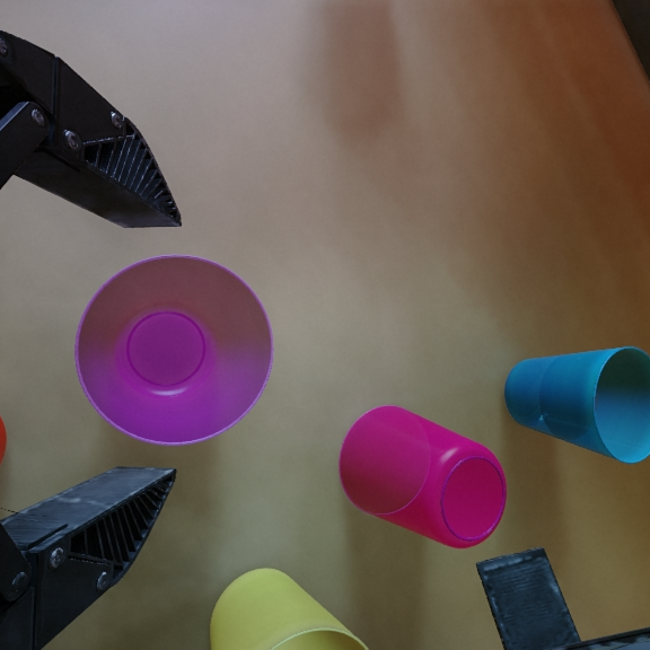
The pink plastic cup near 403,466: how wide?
2.5 inches
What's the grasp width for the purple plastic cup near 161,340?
3.2 inches
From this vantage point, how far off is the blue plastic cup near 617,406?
12.7 inches
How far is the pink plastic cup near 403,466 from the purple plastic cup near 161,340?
6.2 inches
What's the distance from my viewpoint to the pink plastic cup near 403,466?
9.4 inches
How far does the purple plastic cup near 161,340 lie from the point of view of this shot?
9.8 inches
